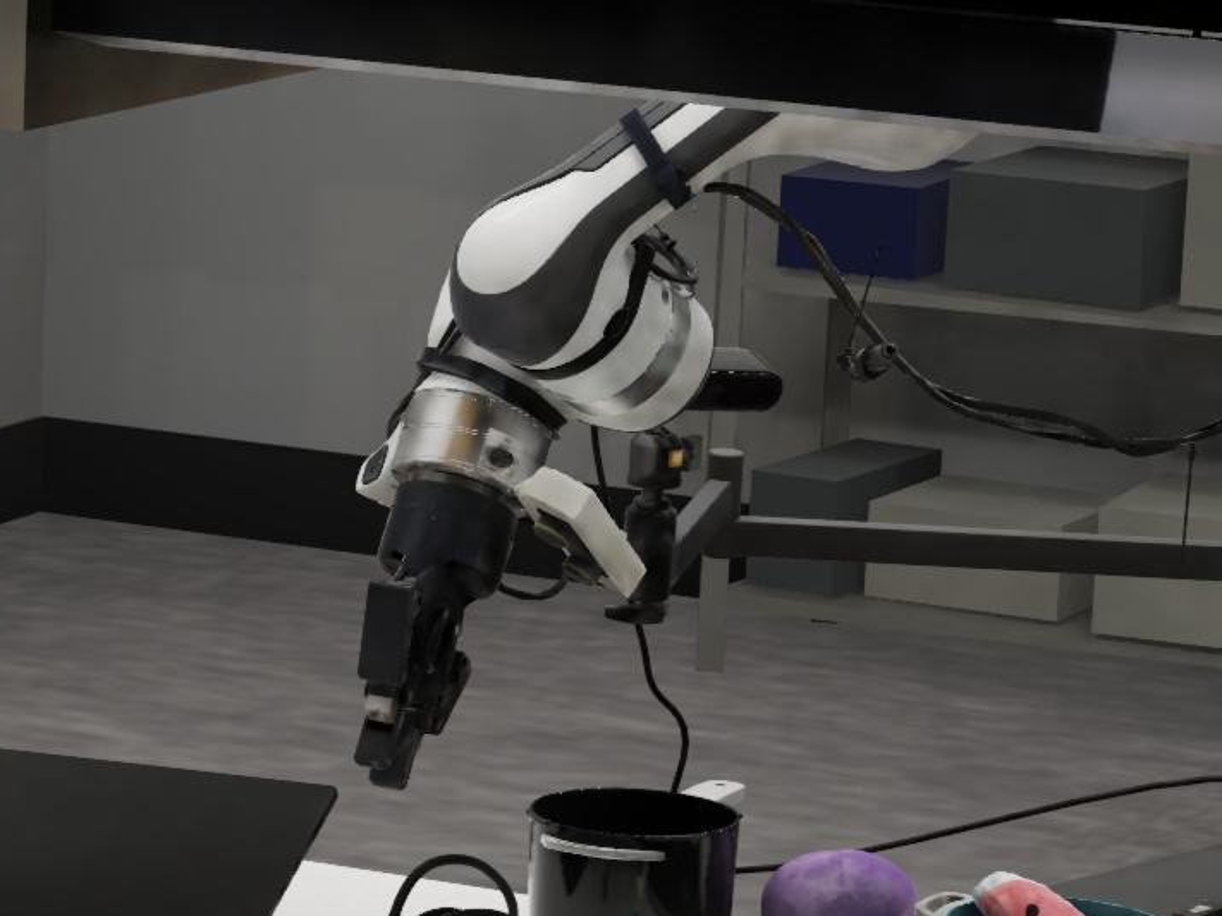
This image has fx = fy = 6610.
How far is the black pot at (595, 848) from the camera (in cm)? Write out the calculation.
Real size ≈ 10.9 cm
Edge pixels: (529, 882), (733, 879)
Size in the image = √((733 - 529)² + (882 - 879)²) = 204 px
Distance = focal length × real size / size in the image = 6610 × 10.9 / 204 = 353.2 cm
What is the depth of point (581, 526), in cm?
384.1
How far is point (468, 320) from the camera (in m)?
3.813
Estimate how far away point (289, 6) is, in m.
2.981
